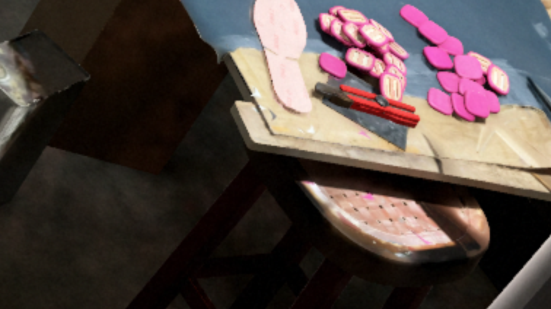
What's the depth to the pale pink insole at pixel (273, 8)?
A: 1.54 meters
B: 0.51 meters
C: 0.89 meters
D: 2.69 meters

D

From the camera, how far is the dark mat at pixel (373, 124)?
A: 4.95 meters
B: 2.61 meters
C: 9.39 meters
D: 17.81 meters

B

Which is closer to the camera if you compare the spot at (465, 238) and the spot at (217, 76)?
A: the spot at (465, 238)
B: the spot at (217, 76)

A

Could you estimate how far the spot at (438, 24) is from the camera?
A: 5.47 meters
B: 1.52 meters
C: 0.80 meters
D: 2.89 meters

D

quick check: the stool at pixel (449, 236) or the spot at (497, 232) closer to cam?
A: the spot at (497, 232)
B: the stool at pixel (449, 236)

B

Camera-to-spot at (369, 70) range?
A: 4.61 meters
B: 2.66 meters
C: 7.99 meters

B

Checking: how far is the spot at (462, 67) from my camera right now?
A: 5.73 meters
B: 2.80 meters

B

What depth does the camera see the spot at (507, 63) at?
A: 2.88 meters
B: 1.93 meters

A

